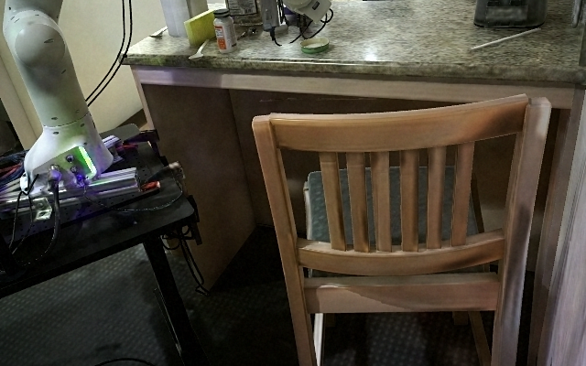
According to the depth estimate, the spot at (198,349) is 5.6 ft from the camera.
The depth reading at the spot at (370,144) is 2.8 ft.
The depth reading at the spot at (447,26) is 4.5 ft.
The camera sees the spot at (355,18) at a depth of 5.0 ft.
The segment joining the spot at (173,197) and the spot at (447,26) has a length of 2.7 ft.
